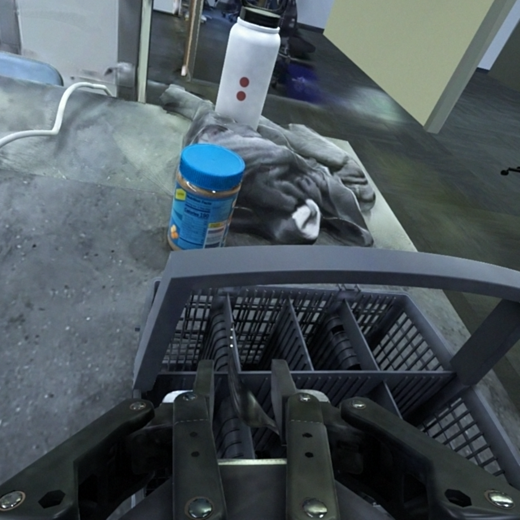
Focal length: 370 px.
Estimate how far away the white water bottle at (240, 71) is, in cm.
66.4
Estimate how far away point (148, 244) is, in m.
0.470
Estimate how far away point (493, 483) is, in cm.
9.6
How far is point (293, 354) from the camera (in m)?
0.272
